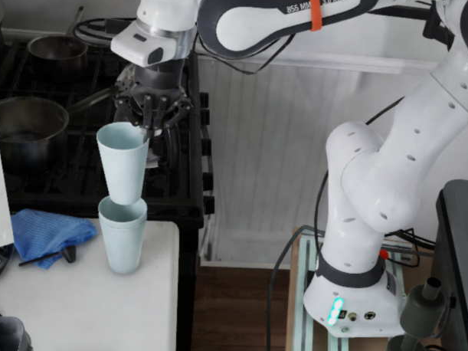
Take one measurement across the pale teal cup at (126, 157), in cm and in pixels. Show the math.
Real size ≈ 14.4 cm
Edge pixels: (119, 121), (136, 201)
Size in the image = sqrt((136 - 119)^2 + (201 - 121)^2) = 82 px
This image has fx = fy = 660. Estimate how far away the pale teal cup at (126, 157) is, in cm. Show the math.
Depth = focal length * real size / size in the image = 660 * 14.4 / 82 = 115.9 cm
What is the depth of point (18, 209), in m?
1.40
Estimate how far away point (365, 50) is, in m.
2.13
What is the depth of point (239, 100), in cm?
220.7
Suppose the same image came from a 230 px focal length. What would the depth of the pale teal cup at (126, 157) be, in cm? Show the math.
Depth = focal length * real size / size in the image = 230 * 14.4 / 82 = 40.4 cm
